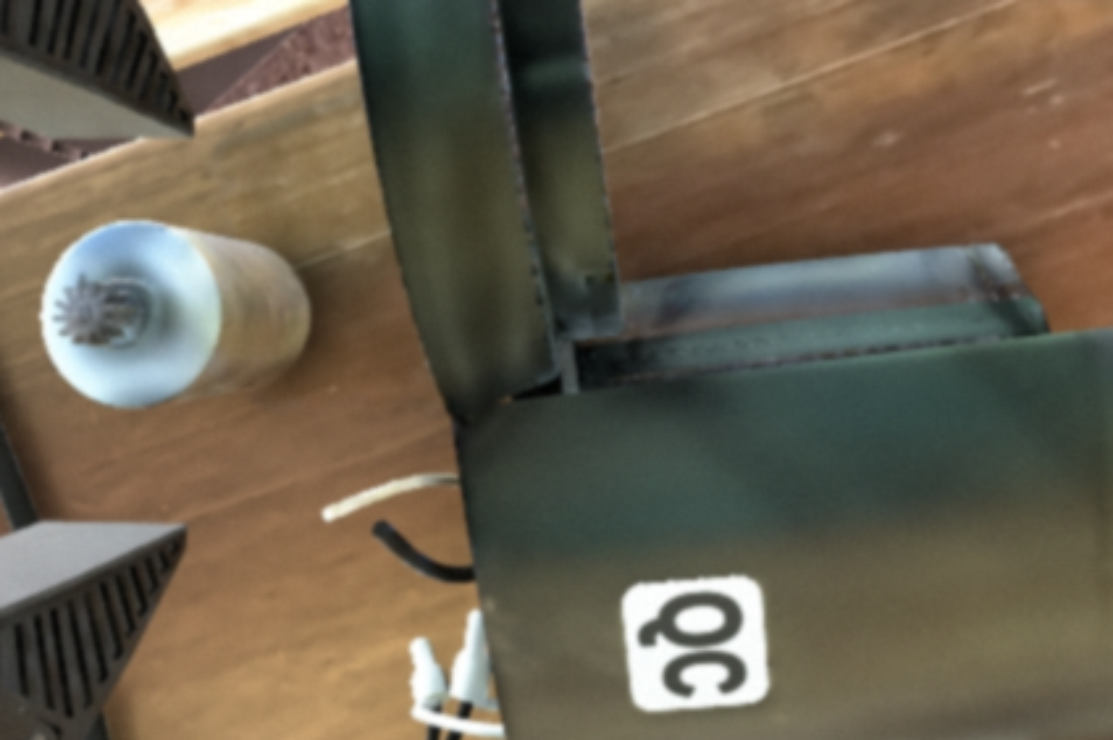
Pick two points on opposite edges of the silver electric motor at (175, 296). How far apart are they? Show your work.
Real size: about 3.3 cm
Edges: (175, 228), (175, 401)
Apparent size = 401 - 228 = 173 px
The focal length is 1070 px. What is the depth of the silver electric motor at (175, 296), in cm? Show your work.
Distance = focal length * real size / apparent size = 1070 * 3.3 / 173 = 20.4 cm
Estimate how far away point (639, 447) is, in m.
0.163
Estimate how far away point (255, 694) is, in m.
0.260
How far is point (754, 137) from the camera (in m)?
0.257
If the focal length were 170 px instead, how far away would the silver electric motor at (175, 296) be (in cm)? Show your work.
Distance = focal length * real size / apparent size = 170 * 3.3 / 173 = 3.2 cm
